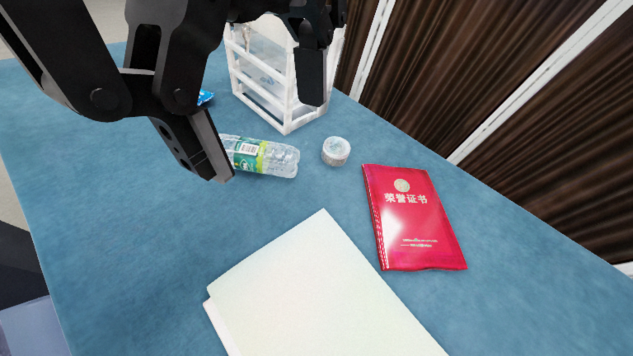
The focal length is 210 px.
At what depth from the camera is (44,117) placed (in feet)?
1.398

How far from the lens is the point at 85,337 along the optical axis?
0.246 metres

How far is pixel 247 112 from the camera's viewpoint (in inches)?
20.69

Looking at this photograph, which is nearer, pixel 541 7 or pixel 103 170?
pixel 103 170

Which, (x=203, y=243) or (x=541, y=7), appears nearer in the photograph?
(x=203, y=243)

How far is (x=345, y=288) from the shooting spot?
0.309 m

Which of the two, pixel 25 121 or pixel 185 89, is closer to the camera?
pixel 185 89

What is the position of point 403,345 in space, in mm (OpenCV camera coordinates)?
(119, 229, 281)

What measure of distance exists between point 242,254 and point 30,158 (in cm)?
42.6

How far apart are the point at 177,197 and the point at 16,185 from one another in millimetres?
247

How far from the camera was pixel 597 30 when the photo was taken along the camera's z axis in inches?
19.59

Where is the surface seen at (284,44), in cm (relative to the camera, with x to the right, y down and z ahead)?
(-5.5, -23.1, 35.6)

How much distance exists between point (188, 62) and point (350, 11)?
0.921 meters

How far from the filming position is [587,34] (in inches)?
20.11

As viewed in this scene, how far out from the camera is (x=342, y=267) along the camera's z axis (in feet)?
1.064

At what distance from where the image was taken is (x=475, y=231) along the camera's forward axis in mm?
413

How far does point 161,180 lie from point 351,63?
80.7 centimetres

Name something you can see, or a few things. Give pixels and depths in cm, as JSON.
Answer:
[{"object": "red certificate booklet", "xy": [397, 225], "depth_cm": 38.1}, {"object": "clear plastic bottle", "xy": [274, 153], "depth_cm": 38.0}]
